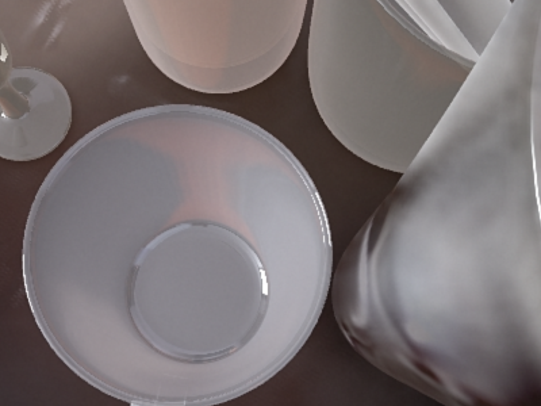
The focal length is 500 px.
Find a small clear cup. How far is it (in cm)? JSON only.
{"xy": [172, 246], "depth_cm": 20.5}
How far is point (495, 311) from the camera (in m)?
0.050
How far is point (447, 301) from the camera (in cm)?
6.5
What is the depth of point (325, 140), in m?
0.216
